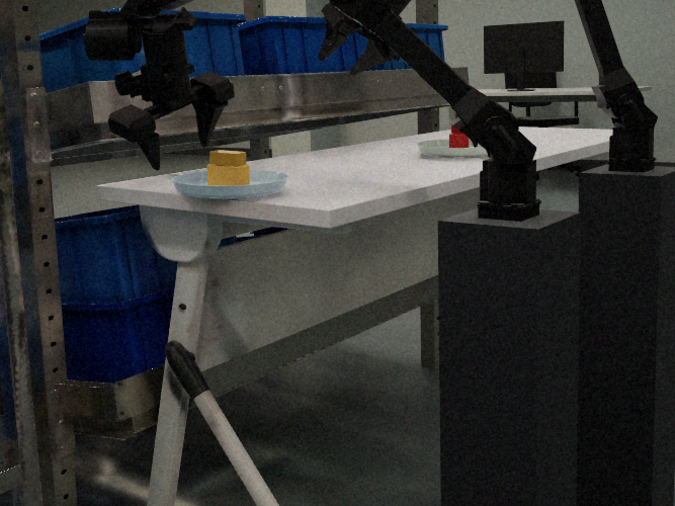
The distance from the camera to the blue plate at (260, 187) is 1.29 metres.
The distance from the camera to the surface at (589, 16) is 1.52 metres.
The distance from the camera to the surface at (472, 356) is 1.18 metres.
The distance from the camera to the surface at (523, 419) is 1.15 metres.
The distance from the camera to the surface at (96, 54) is 1.16 metres.
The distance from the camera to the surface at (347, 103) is 2.05 metres.
